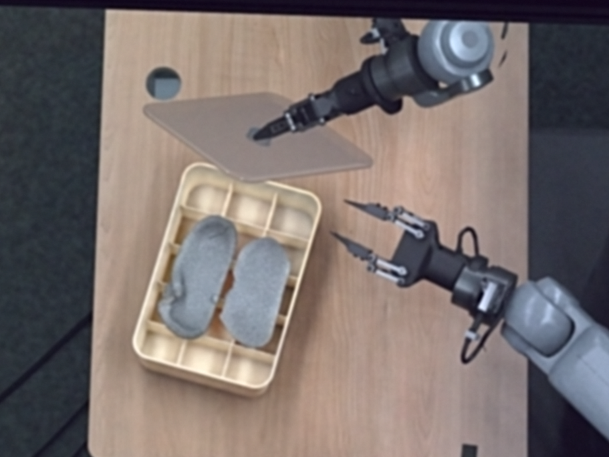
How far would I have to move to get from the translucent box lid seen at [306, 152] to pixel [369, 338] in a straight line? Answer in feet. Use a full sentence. distance from the translucent box lid seen at [306, 152] to pixel [369, 338] is roughly 1.1 ft
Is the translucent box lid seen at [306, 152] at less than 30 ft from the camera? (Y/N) Y.
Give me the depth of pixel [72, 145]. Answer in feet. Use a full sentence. The distance from the camera to pixel [72, 145] comes out to 17.7 ft.
